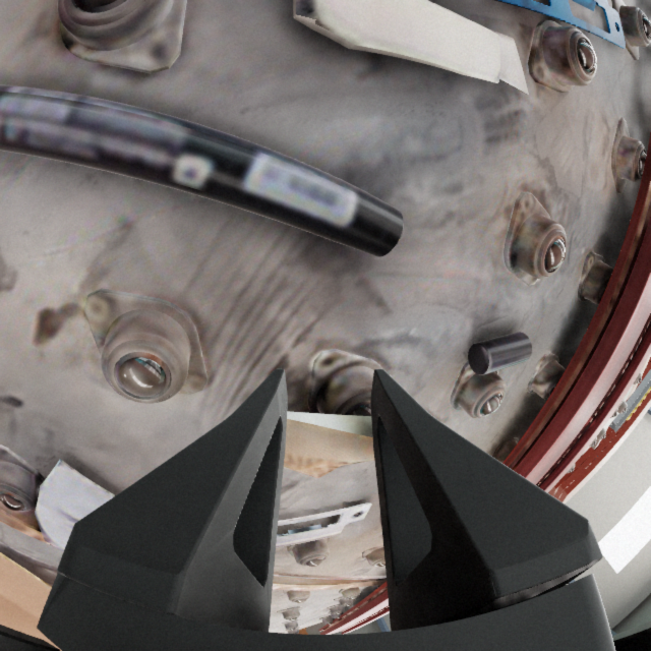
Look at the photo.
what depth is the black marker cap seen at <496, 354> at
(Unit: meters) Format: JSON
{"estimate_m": 0.126}
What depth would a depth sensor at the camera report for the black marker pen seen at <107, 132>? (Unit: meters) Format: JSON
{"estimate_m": 0.044}
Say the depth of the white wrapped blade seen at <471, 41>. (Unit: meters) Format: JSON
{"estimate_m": 0.063}
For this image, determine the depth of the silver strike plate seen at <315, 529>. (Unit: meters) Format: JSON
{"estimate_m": 0.178}
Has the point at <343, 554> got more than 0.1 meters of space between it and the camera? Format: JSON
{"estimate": true}
